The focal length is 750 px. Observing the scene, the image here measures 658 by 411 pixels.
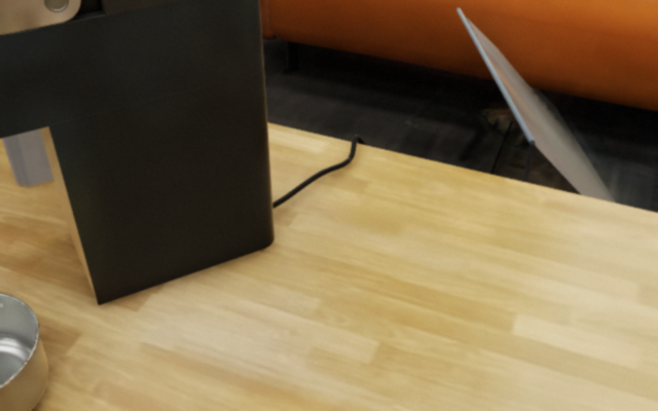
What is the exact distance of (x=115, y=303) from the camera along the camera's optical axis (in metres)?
0.697

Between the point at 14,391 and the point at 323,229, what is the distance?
332 mm

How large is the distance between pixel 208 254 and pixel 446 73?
196.0 cm

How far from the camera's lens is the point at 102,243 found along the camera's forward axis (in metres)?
0.653

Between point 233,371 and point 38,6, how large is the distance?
323 millimetres

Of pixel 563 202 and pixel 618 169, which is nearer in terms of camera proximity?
pixel 563 202

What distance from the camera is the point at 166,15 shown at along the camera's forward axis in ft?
1.852

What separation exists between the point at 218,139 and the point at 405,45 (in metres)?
1.605

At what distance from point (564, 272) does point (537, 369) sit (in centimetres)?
12.8

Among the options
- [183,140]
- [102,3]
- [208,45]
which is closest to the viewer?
[102,3]

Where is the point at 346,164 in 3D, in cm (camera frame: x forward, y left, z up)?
(85.7, -2.0, 4.6)

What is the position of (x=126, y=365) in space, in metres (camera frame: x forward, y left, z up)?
(0.641, 0.172, -0.136)

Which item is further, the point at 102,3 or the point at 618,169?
the point at 618,169

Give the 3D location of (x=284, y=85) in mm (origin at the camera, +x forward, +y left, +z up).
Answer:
(2484, 147, 394)

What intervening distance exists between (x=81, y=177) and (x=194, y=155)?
0.095 m

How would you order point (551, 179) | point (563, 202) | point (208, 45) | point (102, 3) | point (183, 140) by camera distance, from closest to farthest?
point (102, 3) → point (208, 45) → point (183, 140) → point (563, 202) → point (551, 179)

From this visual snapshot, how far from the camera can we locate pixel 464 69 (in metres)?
2.155

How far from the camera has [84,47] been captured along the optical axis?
549 mm

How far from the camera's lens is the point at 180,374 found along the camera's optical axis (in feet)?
2.077

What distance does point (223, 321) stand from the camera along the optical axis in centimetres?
68.0

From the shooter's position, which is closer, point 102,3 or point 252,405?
point 102,3

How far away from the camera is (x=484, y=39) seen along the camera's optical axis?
76.63 inches

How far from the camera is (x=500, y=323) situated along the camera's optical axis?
67.7cm
